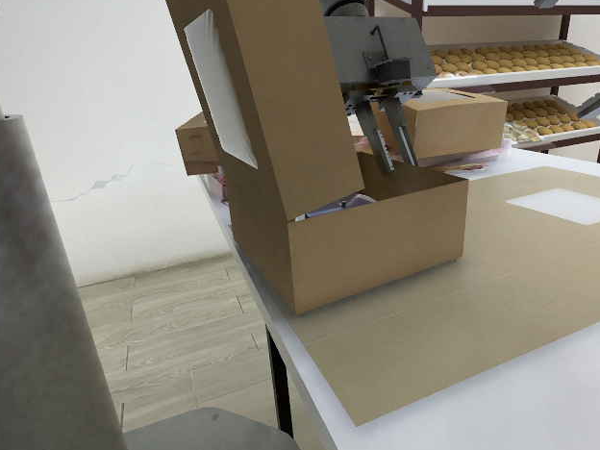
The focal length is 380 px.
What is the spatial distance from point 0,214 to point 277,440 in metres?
0.568

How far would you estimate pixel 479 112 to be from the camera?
549mm

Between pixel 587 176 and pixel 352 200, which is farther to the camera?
pixel 587 176

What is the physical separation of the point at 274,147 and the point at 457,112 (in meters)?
0.420

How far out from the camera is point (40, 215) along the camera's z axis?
0.840 ft

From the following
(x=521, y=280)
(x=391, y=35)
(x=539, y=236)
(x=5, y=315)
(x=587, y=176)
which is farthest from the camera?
(x=587, y=176)

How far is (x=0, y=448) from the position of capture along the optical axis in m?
0.240

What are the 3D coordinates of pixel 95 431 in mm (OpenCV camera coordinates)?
(-157, 159, 304)

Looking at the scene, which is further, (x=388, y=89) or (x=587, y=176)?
(x=587, y=176)

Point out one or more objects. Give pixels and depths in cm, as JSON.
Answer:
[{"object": "open brown window box", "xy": [230, 50], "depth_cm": 20.7}]

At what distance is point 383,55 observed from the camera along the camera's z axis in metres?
0.370

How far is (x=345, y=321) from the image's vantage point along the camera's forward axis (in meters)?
0.258

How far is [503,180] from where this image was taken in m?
0.530

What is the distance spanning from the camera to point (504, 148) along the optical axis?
64.7 cm

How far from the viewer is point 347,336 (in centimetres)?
24.4

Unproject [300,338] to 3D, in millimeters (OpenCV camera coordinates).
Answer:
(1, 73, 245)

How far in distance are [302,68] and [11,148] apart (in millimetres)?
182

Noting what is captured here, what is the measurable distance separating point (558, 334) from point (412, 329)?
86mm
